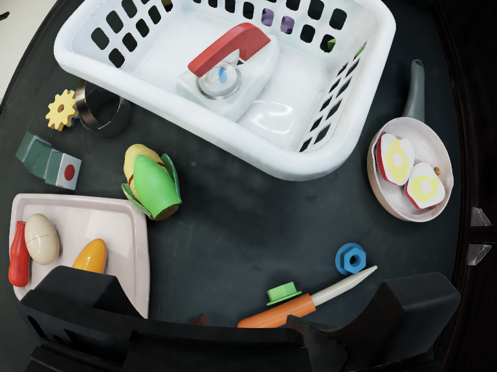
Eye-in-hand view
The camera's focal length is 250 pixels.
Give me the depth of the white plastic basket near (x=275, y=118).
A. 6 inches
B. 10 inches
B
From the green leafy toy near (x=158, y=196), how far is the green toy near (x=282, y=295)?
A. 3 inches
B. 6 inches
B
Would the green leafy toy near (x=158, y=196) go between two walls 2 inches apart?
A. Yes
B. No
A
